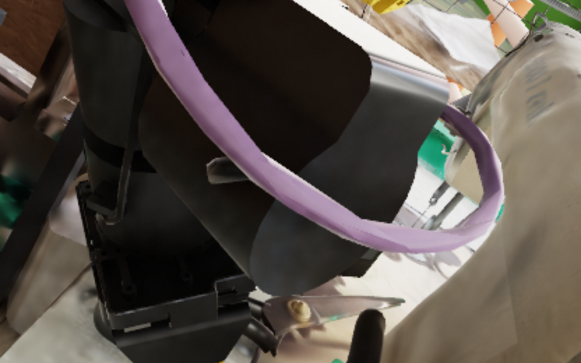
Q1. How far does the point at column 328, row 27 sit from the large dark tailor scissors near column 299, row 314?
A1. 29.5 centimetres

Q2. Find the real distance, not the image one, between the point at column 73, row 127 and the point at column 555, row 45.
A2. 77.1 centimetres

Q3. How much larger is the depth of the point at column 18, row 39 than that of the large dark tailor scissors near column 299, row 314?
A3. 95.3 centimetres

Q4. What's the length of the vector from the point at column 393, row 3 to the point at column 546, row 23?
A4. 33.3 centimetres

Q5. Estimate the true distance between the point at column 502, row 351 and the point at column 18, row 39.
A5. 133.3 centimetres

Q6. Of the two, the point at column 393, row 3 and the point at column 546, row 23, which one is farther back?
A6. the point at column 393, row 3

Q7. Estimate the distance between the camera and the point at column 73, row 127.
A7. 108.4 centimetres

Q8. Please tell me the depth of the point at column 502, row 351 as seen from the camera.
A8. 27.6 centimetres

